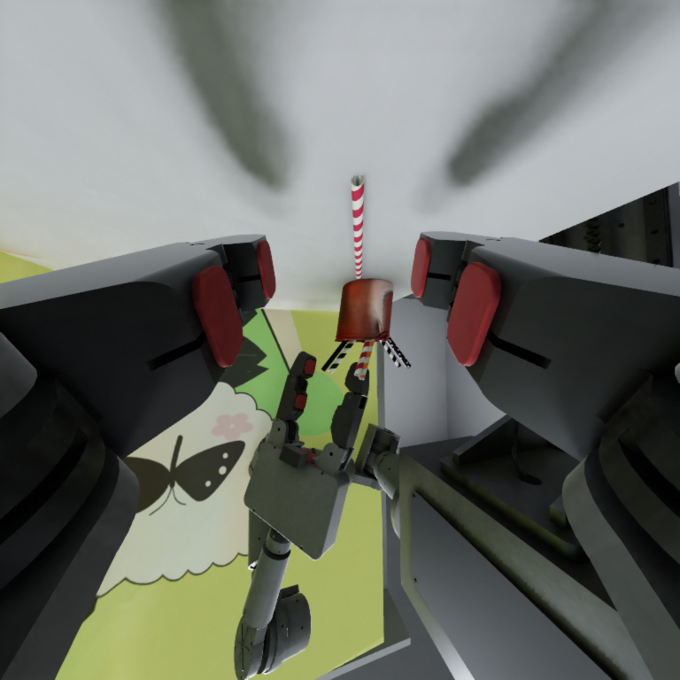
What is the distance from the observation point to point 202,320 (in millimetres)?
67

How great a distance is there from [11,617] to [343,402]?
36.2 cm

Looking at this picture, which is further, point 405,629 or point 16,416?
point 405,629

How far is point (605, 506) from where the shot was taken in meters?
0.038

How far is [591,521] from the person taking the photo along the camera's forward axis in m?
0.039

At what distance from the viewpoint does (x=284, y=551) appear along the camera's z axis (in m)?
0.352

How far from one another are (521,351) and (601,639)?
10.69 inches

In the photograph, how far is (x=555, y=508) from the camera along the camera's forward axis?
0.208m

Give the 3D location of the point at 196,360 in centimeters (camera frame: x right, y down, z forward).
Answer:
(-4.3, 0.6, 6.5)

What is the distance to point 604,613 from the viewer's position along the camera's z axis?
0.512ft

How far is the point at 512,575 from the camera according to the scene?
0.703 feet

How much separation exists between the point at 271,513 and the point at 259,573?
7.9cm

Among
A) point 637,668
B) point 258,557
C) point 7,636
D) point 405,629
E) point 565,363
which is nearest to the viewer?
point 7,636

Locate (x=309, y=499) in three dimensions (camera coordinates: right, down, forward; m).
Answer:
(-0.049, 0.256, 0.347)

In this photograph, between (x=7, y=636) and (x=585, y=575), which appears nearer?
(x=7, y=636)

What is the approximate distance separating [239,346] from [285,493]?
38.1 centimetres

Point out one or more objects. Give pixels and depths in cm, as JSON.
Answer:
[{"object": "red container", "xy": [374, 320], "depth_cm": 36.1}]

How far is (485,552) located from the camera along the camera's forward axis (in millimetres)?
241
